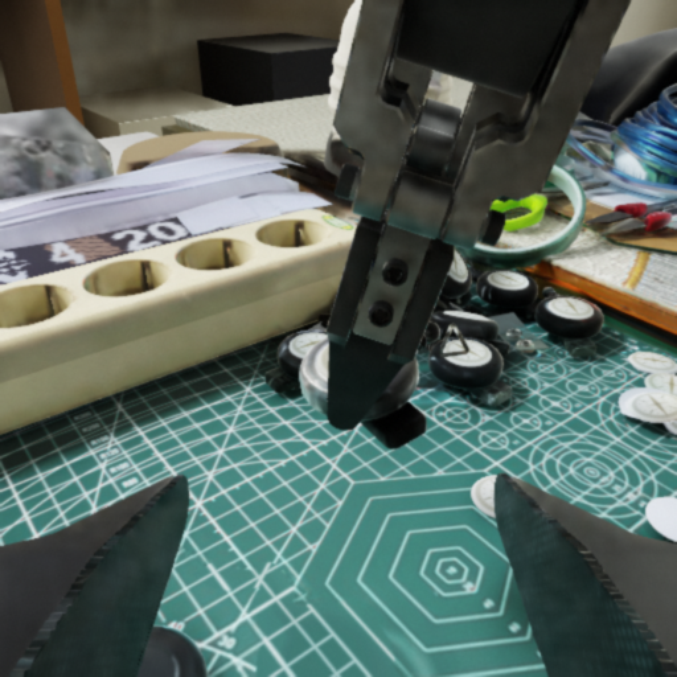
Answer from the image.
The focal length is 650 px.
- How far does the white round disc at [665, 406] lie from the point of view of this shot? (in cm) Round it. Return JSON.
- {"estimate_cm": 27}
- In terms of distance to the camera, which is greater: the pale green ring at [579, 204] or the blue cable coil at [635, 160]? Return JSON.
- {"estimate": "blue cable coil"}
- How much distance separates the camera from the spot at [265, 385]? (in cm) Round it. Return JSON.
- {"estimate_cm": 29}
- How far back from the lens is the spot at [106, 287]? (in cm) Round it. Return JSON.
- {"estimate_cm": 31}
- Which lies at the greater depth: the black round dial at [574, 329] or the spot at [0, 21]? Return JSON.
- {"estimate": "spot at [0, 21]"}
- What is the Euclidean distance between the spot at [265, 385] and the pale green ring at [579, 204]? (in cm) Round it. Return JSON.
- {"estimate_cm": 21}
- From where this photo was taken, how far away is the spot at [124, 72]? (in cm) Round it. Return JSON.
- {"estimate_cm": 145}
- which is deeper the spot at [269, 114] or the spot at [627, 300]
Return JSON.
- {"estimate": "spot at [269, 114]"}
